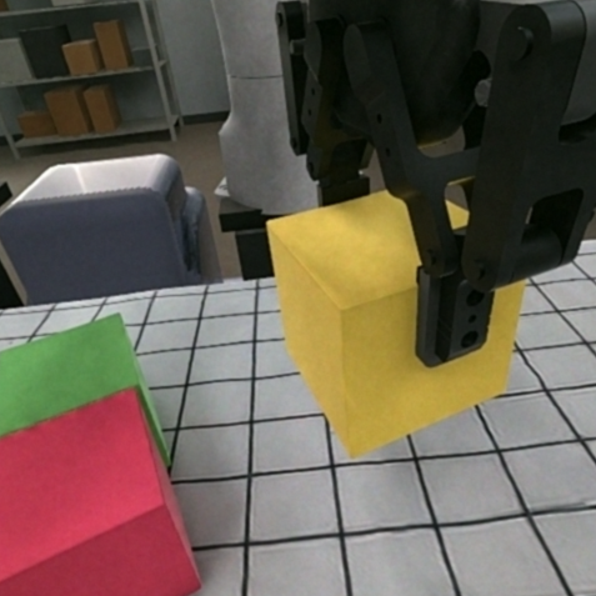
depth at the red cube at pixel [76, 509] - 179 millimeters
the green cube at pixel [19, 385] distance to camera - 242 millimeters
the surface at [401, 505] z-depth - 243 millimeters
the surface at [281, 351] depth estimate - 348 millimeters
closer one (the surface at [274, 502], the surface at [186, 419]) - The surface at [274, 502]
